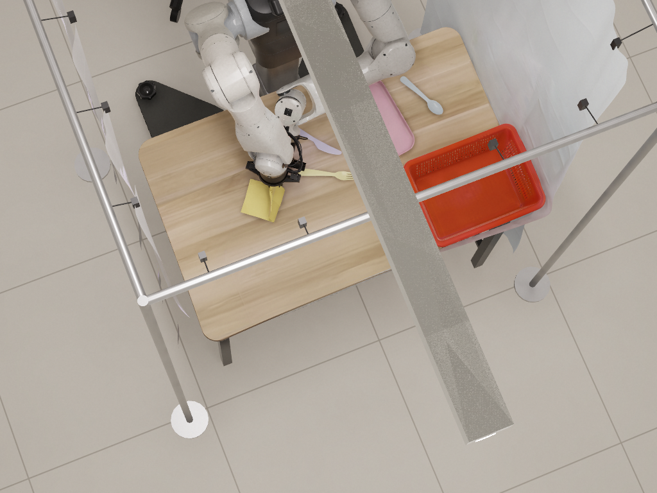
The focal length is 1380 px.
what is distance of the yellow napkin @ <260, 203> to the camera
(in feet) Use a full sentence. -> From where the picture was taken, the yellow napkin @ <260, 203> is about 12.5 ft away.
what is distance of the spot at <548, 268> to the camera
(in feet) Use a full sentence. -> From where the picture was taken, the spot at <548, 268> is about 14.1 ft away.
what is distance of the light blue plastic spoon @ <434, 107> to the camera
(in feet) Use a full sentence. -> From where the picture was taken, the light blue plastic spoon @ <434, 107> is about 12.9 ft away.
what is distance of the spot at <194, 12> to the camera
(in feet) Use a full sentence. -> From where the picture was taken, the spot at <194, 12> is about 11.3 ft away.
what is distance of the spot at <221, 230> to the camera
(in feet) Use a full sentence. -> From where the picture was taken, the spot at <221, 230> is about 12.5 ft away.
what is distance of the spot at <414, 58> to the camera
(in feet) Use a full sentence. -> From where the picture was taken, the spot at <414, 58> is about 12.1 ft away.
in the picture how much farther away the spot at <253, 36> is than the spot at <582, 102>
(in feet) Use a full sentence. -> Depth-wise, the spot at <253, 36> exceeds the spot at <582, 102> by 2.0 ft.
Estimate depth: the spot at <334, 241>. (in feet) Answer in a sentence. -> The distance between the camera and the spot at <334, 241> comes out to 12.5 ft.
